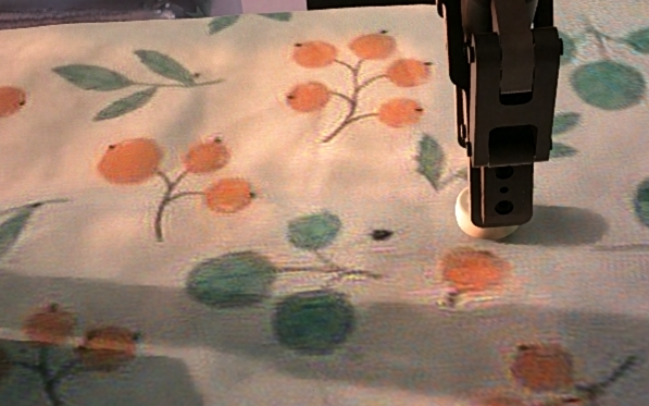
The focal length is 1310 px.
> camera to pixel (x=177, y=111) distance pls
In m, please. Leave out the unit.
0.571
> What's the distance to pixel (x=361, y=42) from the camera position? In m, please. Leave out the unit.
0.601
> From this vantage point, how far off is pixel (x=465, y=214)? In m, please. Leave out the unit.
0.492
> How far is pixel (x=177, y=111) located from pixel (x=136, y=183)? In m, please. Leave out the unit.
0.048
> Give an estimate of the distance between pixel (x=333, y=195) and pixel (x=225, y=56). In m, please. Leave out the unit.
0.112
> how far away is pixel (x=225, y=56) from the camera in this shot
In m, please. Leave out the unit.
0.602
